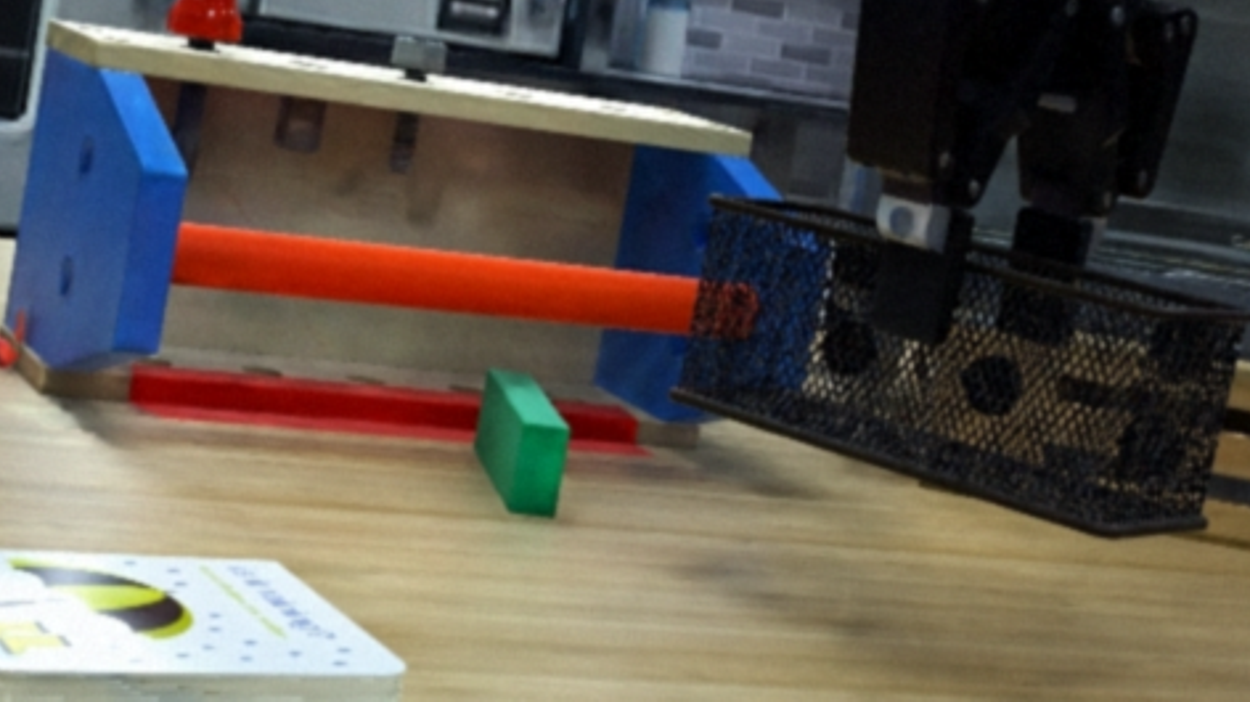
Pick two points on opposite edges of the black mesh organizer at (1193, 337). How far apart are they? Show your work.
Physical size ≈ 15.7 cm
Edge pixels: (694, 305), (1220, 434)
Apparent size = √((1220 − 694)² + (434 − 305)²) = 542 px
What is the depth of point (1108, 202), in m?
0.746
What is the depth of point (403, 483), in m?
0.821
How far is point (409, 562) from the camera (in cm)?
72.1
